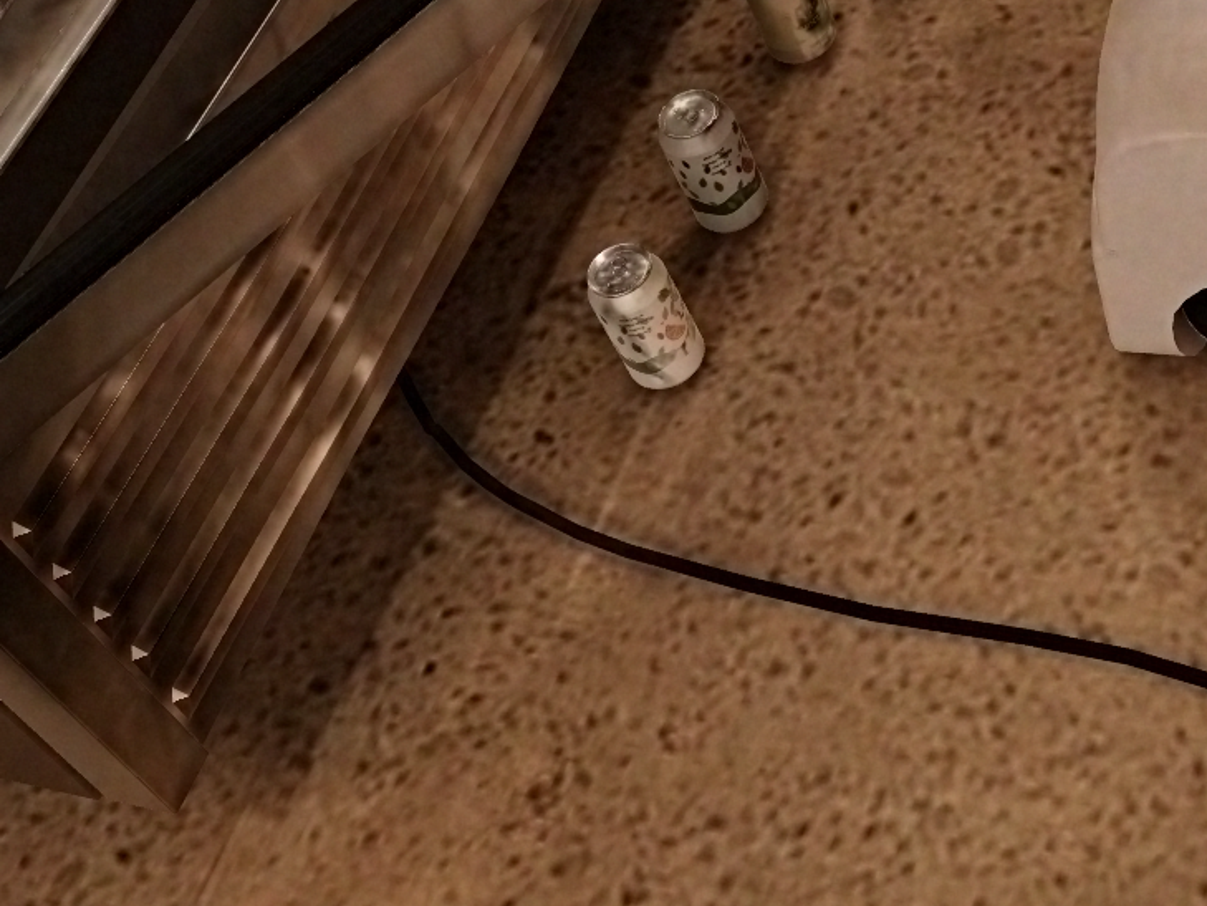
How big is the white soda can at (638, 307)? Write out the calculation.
True size ≈ 12.7 cm
Opposite edges: (608, 248), (679, 384)
Apparent size = √((679 − 608)² + (384 − 248)²) = 153 px
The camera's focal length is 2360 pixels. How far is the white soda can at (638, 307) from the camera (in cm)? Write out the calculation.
Depth = focal length × true size / apparent size = 2360 × 12.7 / 153 = 195.9 cm
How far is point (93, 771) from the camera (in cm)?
159.7
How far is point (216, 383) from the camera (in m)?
1.63
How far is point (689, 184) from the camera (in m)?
1.97
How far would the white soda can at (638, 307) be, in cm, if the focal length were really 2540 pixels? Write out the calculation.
Depth = focal length × true size / apparent size = 2540 × 12.7 / 153 = 210.8 cm
